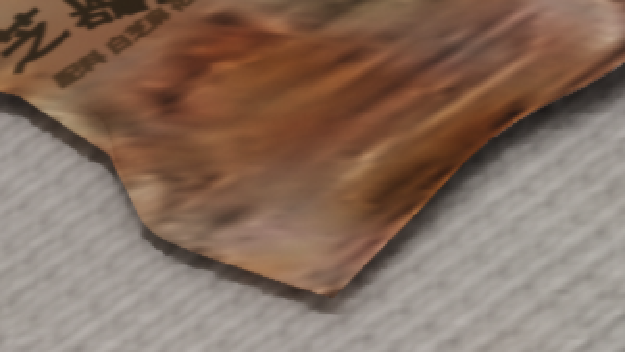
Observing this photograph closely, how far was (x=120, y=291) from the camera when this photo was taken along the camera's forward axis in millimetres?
918

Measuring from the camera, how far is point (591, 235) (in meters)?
0.907

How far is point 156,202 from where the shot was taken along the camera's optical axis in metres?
0.930

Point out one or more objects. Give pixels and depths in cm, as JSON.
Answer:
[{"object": "brown spout pouch", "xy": [333, 77], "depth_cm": 94.8}]

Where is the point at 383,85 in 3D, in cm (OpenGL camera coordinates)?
(1.7, 2.1, -94.3)

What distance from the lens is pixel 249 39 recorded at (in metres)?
0.963

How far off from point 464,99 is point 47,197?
10.2 cm

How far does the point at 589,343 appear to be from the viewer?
881 mm

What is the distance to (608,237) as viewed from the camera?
35.66 inches

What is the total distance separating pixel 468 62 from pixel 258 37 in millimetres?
54

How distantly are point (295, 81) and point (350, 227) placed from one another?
0.171 ft

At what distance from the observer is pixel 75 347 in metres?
0.906

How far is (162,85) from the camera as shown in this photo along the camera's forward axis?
957 mm

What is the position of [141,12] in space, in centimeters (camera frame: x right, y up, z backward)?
(-4.2, 4.0, -97.7)
